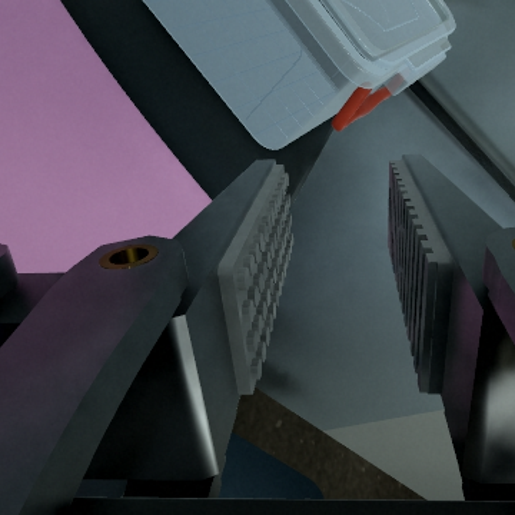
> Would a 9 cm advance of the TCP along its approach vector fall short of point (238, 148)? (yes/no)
Yes.
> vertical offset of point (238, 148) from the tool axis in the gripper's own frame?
2.0 cm down.
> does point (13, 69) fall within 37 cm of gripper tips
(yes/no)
Yes.
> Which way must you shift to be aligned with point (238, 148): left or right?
left
